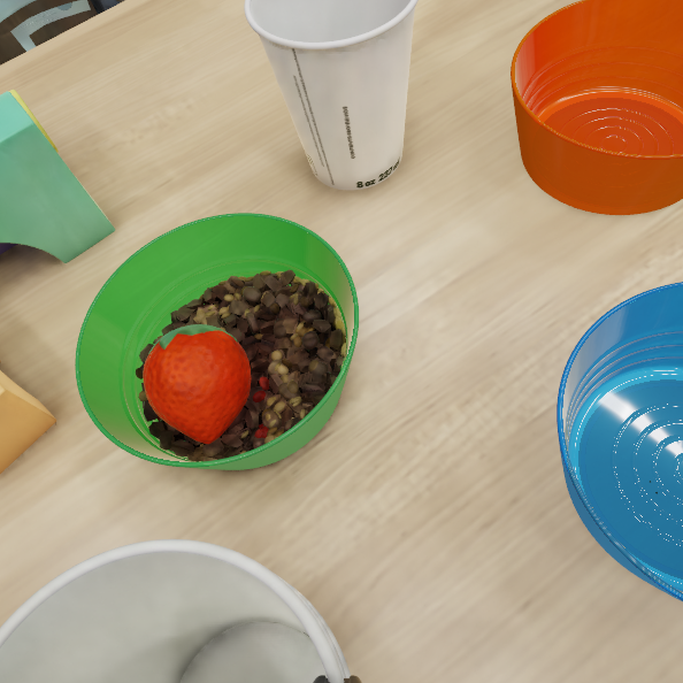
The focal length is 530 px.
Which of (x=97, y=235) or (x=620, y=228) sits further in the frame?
(x=97, y=235)

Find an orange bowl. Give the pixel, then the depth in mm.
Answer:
[642,67], 303 mm

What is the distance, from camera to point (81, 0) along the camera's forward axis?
2.256ft

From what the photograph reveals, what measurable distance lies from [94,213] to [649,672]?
0.338 meters

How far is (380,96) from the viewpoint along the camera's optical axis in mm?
258

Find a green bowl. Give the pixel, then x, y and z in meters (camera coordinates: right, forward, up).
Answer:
(114, 352), at (-0.103, 0.240, -0.005)

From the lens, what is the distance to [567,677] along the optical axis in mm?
180

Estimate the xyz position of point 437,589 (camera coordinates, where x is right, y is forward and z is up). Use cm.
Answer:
(3.8, 20.0, -9.7)

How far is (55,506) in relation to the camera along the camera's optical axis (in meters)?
0.241

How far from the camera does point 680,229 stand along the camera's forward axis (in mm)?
266

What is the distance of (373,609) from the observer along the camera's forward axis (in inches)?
7.87

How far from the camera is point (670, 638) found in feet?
0.595

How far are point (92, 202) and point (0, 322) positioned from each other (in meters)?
0.085

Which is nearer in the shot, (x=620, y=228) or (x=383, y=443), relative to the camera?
(x=383, y=443)

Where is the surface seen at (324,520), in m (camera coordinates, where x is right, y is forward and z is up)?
(-0.007, 0.220, -0.076)

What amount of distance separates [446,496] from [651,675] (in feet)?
0.302

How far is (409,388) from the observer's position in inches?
9.62

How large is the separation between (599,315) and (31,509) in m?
0.280

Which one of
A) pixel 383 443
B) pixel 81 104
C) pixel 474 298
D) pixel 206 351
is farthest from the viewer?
pixel 81 104
